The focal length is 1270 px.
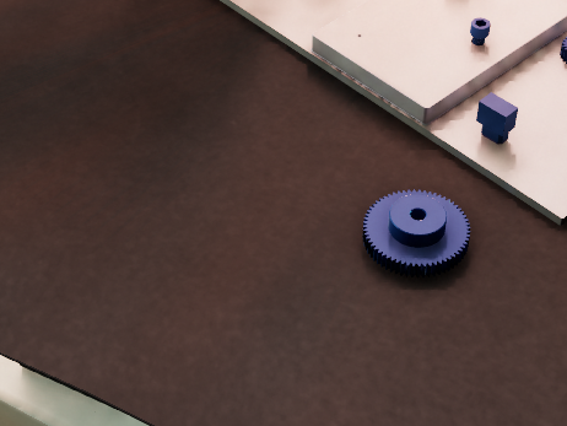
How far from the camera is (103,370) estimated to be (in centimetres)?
68.3

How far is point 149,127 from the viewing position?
2.695 ft

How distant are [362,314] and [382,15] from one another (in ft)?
0.818

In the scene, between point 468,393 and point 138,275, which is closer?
point 468,393

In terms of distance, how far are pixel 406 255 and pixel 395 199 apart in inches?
1.80

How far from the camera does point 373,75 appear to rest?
2.711ft

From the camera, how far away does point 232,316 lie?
0.710m

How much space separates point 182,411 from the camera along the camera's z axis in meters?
0.664

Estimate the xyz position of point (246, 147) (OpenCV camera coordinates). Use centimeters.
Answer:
(-2.4, -4.1, 80.7)

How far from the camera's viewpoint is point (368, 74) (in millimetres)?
829

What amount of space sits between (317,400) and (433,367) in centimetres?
6.7

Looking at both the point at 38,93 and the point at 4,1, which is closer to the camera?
the point at 38,93

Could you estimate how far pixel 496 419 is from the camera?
0.661 m

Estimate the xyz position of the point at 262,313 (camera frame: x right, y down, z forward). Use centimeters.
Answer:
(-1.2, 5.6, 71.1)

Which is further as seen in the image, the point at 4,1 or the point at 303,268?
the point at 4,1

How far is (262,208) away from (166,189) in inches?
2.41

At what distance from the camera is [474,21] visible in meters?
0.841
